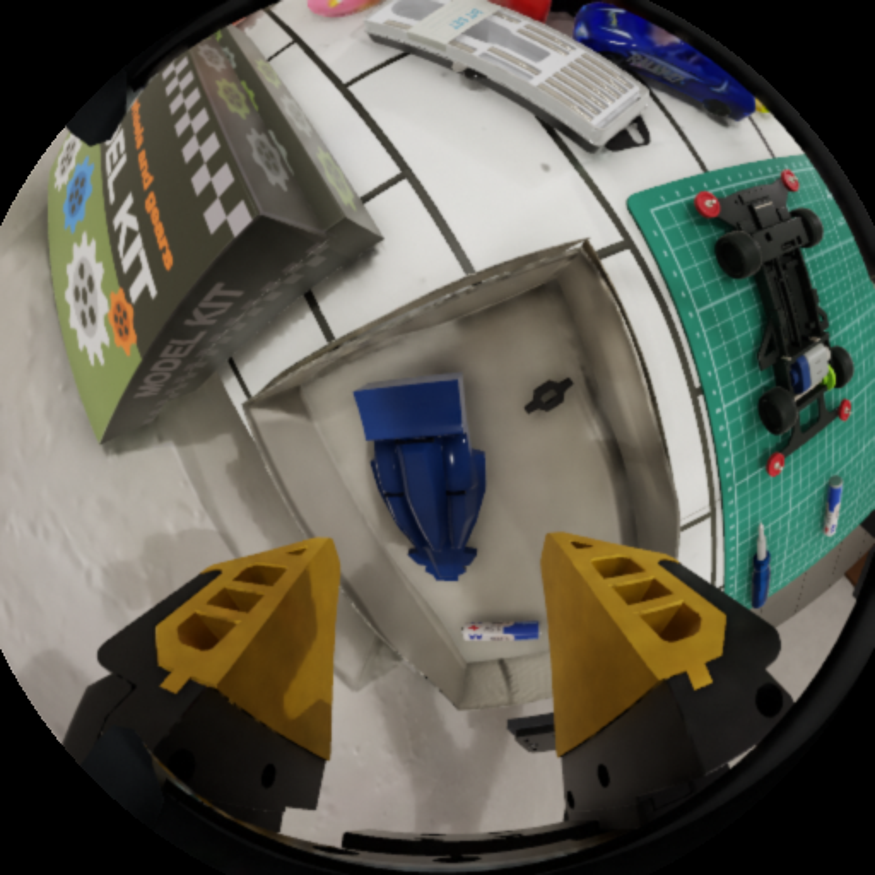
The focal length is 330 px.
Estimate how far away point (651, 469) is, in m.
0.117
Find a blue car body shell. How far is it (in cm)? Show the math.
Position in the image: (438, 522)
Opposite edges: (378, 490), (485, 463)
Span in pixels = sqrt((485 - 378)^2 + (490 - 463)^2) = 110 px
Physical span ≈ 5.5 cm
Depth = focal length * physical span / span in pixels = 330 * 5.5 / 110 = 16.5 cm
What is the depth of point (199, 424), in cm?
18.7
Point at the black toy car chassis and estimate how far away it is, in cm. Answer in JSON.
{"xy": [751, 253], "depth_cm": 7.9}
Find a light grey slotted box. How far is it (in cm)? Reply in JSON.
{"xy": [595, 99], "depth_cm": 7.4}
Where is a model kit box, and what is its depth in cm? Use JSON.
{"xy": [164, 265], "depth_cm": 6.9}
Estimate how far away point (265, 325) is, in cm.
15.5
